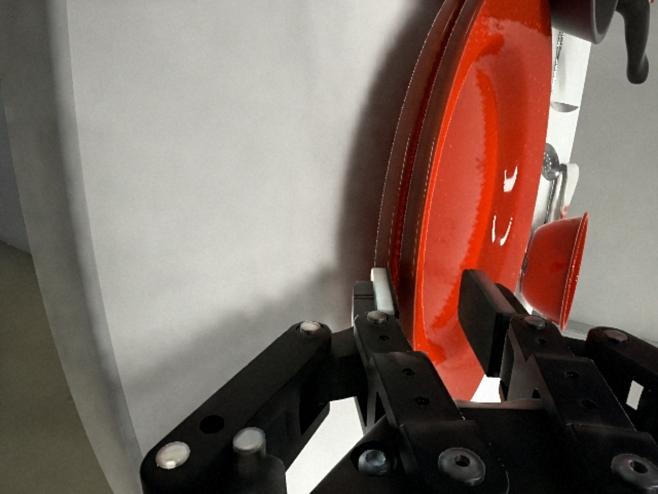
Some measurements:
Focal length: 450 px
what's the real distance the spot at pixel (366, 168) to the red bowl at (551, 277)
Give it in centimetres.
Approx. 46.6 centimetres.
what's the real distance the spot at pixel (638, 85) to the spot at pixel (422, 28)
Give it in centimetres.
Approx. 135.8 centimetres.
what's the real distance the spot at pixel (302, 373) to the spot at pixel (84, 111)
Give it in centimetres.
Approx. 7.2 centimetres.
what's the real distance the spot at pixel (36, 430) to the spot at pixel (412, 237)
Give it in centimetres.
Approx. 95.6 centimetres.
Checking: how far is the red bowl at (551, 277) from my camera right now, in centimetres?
Approx. 56.5 centimetres.
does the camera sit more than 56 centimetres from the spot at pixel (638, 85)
Yes.
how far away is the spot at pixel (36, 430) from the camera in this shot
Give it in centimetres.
Approx. 83.7 centimetres.
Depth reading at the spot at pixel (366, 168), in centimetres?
Approx. 18.9 centimetres.
